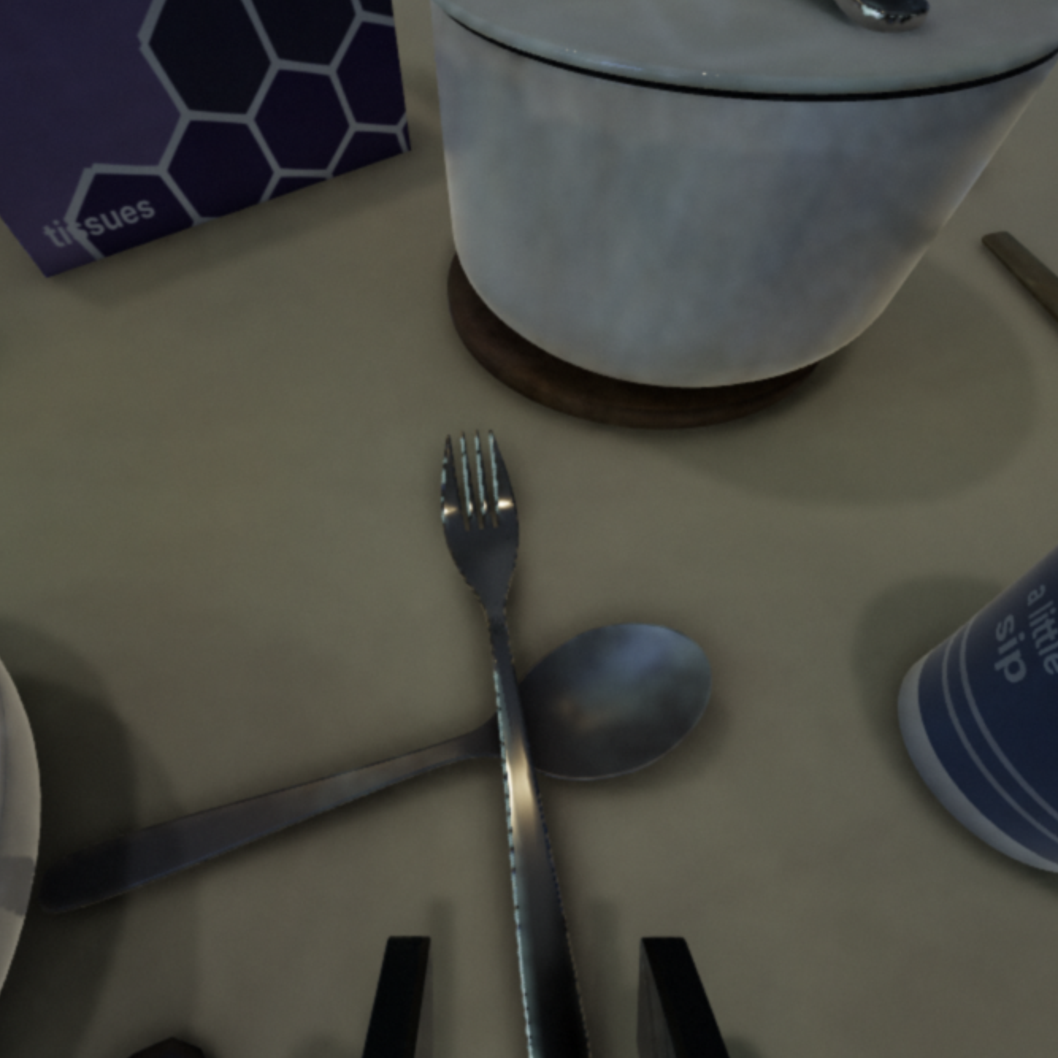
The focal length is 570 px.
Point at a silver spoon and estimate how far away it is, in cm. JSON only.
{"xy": [594, 700], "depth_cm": 17.2}
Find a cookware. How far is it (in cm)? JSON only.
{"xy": [803, 24], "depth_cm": 14.7}
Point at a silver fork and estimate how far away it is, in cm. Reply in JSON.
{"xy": [567, 1031], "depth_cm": 12.9}
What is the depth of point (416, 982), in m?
0.082
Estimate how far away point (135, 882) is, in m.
0.147
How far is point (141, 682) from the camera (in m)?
0.179
